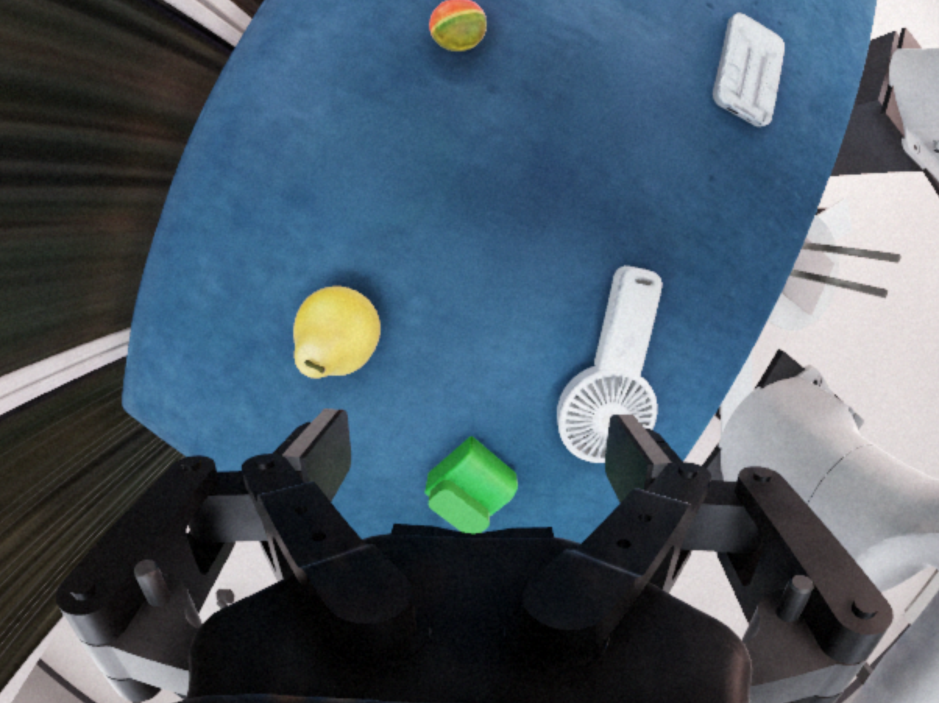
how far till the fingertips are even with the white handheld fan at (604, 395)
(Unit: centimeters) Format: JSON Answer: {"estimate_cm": 24}
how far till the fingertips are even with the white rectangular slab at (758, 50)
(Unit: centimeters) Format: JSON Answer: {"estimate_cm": 23}
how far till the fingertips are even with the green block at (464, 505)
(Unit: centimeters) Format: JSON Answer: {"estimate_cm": 20}
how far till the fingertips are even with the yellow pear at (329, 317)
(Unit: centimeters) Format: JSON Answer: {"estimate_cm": 18}
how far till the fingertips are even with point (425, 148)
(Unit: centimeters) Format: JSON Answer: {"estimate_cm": 24}
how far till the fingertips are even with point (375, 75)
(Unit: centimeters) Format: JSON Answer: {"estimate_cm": 24}
